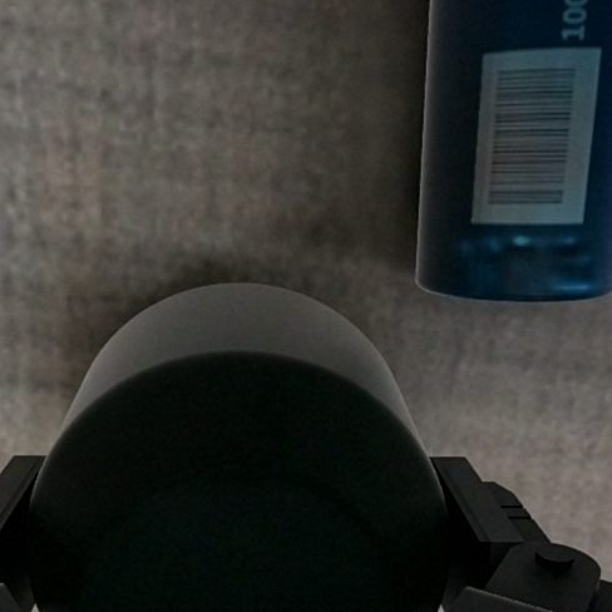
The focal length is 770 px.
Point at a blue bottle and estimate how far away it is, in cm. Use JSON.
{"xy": [523, 222], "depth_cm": 14.5}
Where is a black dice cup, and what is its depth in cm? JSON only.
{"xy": [309, 463], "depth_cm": 10.7}
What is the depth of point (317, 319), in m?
0.15
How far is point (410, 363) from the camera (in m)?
0.19
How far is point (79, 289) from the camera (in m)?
0.19
